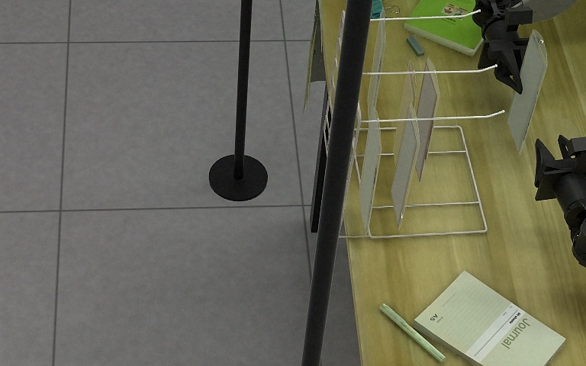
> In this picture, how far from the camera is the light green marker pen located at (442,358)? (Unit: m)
2.06 m.
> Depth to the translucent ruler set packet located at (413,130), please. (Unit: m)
2.02 m.
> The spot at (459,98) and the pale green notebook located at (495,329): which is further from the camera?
The spot at (459,98).
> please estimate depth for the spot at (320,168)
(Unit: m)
2.99 m.
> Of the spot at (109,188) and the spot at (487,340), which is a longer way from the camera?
The spot at (109,188).
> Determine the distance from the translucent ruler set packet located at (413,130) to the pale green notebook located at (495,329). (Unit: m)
0.36 m.
